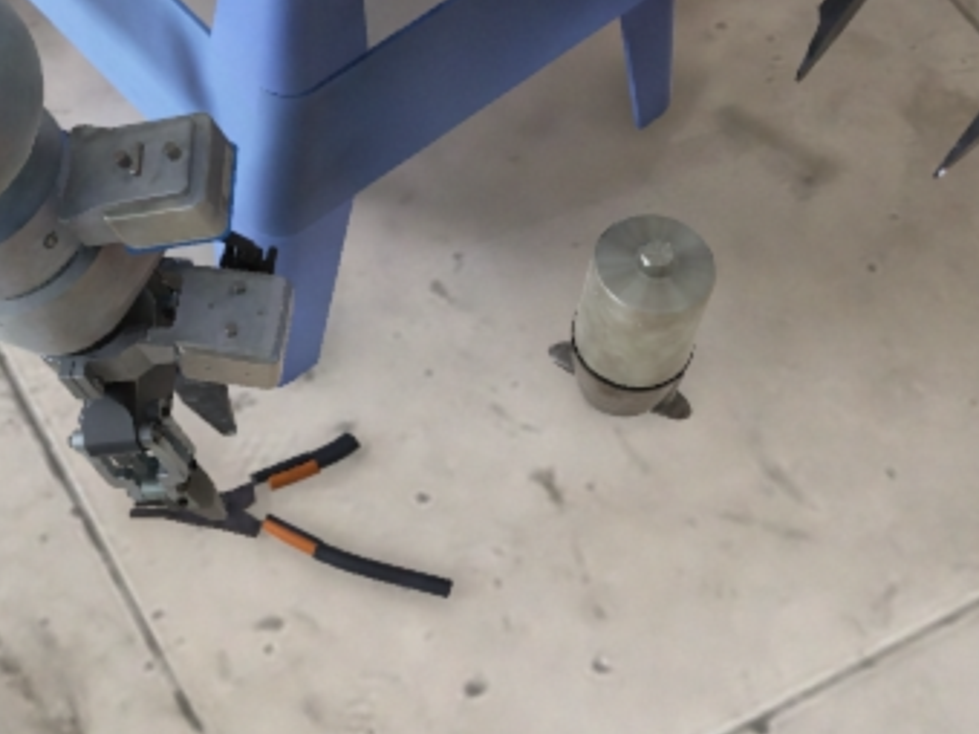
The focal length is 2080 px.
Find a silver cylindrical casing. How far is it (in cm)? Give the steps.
Pixel: (636, 290)
Edge pixels: (615, 384), (670, 219)
Span in pixels = sqrt((670 - 615)^2 + (384 - 219)^2) = 174 px
Real span: about 8.6 cm
Depth = focal length * real span / span in pixels = 2080 * 8.6 / 174 = 102.8 cm
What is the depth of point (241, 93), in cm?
92.5
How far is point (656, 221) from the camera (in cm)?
97.7
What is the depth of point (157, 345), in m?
0.83
